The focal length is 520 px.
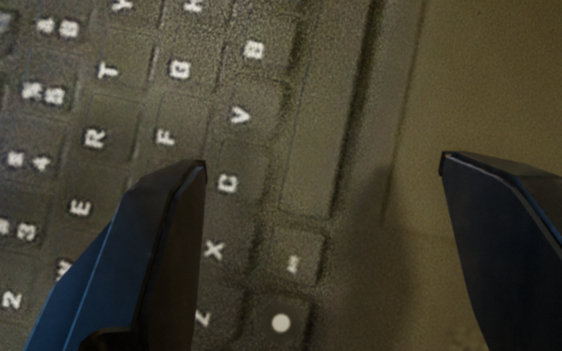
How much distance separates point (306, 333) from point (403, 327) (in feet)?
0.086

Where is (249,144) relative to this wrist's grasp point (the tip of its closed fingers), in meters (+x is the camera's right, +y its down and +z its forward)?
(-0.018, -0.006, 0.029)

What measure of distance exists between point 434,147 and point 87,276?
9.9 cm

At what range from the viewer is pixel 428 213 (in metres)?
0.141

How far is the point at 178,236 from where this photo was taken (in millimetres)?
79

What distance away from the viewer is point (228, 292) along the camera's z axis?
13.8cm

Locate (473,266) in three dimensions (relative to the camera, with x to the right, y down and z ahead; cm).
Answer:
(3.4, 1.6, 9.2)

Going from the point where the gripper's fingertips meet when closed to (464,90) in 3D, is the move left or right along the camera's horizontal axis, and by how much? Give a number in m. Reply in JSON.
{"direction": "right", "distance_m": 0.040}

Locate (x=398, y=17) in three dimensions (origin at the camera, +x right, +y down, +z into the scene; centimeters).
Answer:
(3.2, -4.3, 14.2)

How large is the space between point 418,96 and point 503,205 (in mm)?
67

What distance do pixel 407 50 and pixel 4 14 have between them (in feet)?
0.351

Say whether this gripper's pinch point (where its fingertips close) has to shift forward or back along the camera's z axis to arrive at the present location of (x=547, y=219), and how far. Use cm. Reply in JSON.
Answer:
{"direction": "back", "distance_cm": 4.0}

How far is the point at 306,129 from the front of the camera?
139mm

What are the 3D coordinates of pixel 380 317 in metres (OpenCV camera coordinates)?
(0.027, 0.038, 0.140)

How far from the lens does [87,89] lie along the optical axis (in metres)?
0.138

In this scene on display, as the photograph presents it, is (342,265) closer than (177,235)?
No

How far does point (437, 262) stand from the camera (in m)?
0.141

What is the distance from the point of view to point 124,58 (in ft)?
0.452

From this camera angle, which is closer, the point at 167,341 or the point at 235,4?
the point at 167,341

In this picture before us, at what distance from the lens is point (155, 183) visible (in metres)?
0.085

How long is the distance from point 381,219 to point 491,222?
56 millimetres

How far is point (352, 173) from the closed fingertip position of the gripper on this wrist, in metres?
0.032

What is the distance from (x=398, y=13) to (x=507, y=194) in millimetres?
79

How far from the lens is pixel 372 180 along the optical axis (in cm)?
14.0

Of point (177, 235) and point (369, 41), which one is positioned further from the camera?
point (369, 41)
